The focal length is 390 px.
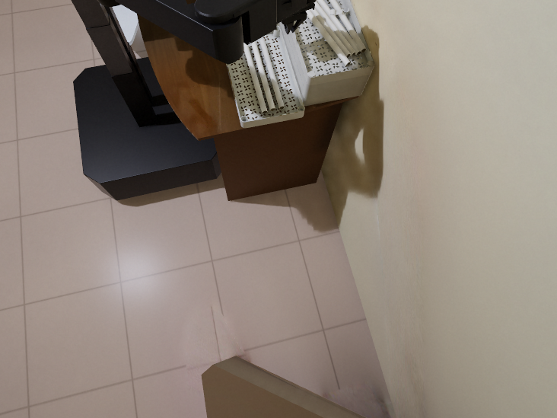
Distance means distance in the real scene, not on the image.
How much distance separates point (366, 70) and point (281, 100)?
263mm

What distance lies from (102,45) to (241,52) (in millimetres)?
706

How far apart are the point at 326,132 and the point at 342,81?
1.187 ft

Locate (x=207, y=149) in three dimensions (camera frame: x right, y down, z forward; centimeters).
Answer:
(-31.4, -26.3, 173.7)

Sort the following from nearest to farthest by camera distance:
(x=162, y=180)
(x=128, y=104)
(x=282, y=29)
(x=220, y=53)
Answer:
(x=220, y=53), (x=282, y=29), (x=128, y=104), (x=162, y=180)

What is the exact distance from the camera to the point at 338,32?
117.6 cm

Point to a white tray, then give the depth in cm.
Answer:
(289, 71), 127.2 cm

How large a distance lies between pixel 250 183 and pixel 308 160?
11.38 inches

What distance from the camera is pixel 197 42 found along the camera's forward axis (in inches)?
31.82

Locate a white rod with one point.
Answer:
[344,61]

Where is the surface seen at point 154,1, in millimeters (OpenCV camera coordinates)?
(-254, -425, 807)

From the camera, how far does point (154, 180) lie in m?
1.77

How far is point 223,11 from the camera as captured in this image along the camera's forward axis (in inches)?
29.60

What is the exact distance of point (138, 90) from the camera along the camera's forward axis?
153.6 centimetres

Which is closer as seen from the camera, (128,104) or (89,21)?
(89,21)

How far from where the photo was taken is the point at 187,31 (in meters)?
0.81

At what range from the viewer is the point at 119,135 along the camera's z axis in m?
1.74

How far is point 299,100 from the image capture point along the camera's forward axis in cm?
123.4

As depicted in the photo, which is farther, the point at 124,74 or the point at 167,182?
the point at 167,182
